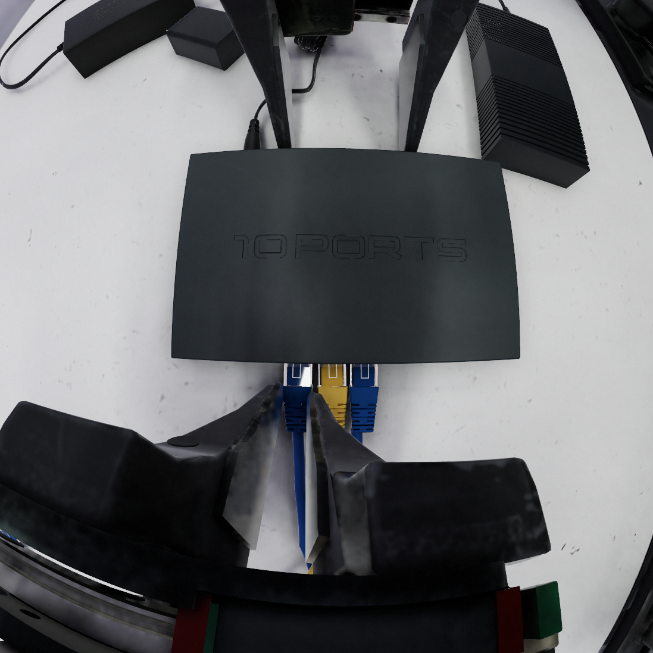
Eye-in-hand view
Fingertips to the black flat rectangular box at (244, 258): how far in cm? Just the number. 5.8
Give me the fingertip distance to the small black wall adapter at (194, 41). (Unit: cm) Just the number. 21.3
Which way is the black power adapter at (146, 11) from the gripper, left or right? left
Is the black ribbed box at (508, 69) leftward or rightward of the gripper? right
